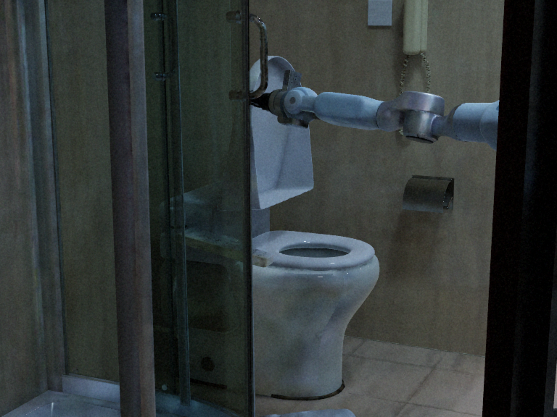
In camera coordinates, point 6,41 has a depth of 2.3 meters.
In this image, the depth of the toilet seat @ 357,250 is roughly 2.8 meters.
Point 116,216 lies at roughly 1.3 meters from the camera.
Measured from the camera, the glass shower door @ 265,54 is 1.7 meters away.
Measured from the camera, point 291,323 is 2.8 meters away.
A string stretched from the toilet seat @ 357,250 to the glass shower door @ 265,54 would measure 1.3 meters.
